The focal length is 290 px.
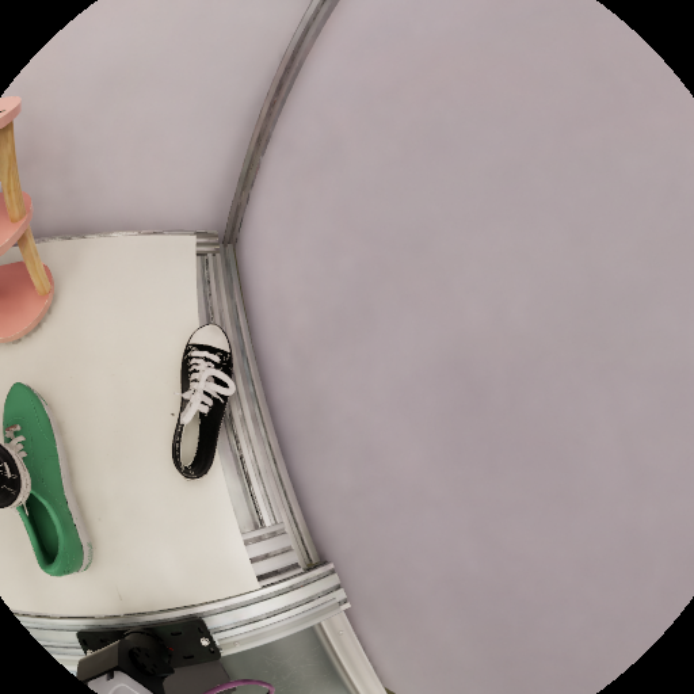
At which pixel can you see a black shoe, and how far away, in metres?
[193, 446], 0.363 metres

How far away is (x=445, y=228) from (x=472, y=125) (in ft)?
0.265

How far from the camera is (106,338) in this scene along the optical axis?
1.257ft

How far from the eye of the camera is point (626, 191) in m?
0.082

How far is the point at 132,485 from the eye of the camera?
0.998 ft

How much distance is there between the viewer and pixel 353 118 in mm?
256

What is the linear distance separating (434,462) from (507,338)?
0.366 ft

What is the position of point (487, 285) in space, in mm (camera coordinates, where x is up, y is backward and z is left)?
(38, -164, -86)

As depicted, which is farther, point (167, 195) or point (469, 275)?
point (167, 195)

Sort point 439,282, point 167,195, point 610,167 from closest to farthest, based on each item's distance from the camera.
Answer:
point 610,167 < point 439,282 < point 167,195

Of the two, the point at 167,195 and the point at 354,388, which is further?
the point at 167,195

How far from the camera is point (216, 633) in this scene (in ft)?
0.787

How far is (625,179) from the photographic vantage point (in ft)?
0.265

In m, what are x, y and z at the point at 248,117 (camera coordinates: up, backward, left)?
(0.436, -0.418, 0.187)

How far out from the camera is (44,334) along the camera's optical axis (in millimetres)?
317

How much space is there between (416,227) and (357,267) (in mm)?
82

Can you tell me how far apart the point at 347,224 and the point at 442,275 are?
0.439 ft

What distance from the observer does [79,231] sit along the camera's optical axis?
0.436 meters

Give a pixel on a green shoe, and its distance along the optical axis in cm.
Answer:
[44,462], 20.6 cm
